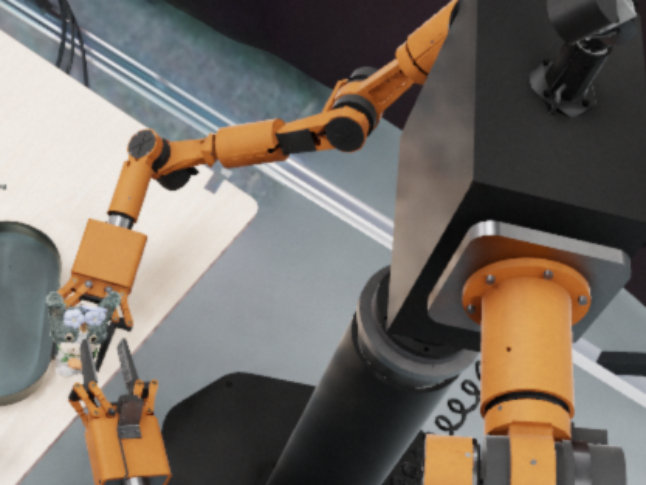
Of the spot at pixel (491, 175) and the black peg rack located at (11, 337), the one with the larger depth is the black peg rack located at (11, 337).
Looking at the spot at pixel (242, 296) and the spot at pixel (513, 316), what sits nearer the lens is the spot at pixel (513, 316).
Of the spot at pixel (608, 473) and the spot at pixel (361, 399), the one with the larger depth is the spot at pixel (361, 399).
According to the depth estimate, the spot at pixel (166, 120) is 2.88 m from the camera.
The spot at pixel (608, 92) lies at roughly 1.13 m from the camera.
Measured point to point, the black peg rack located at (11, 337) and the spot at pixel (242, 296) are 0.95 m apart.
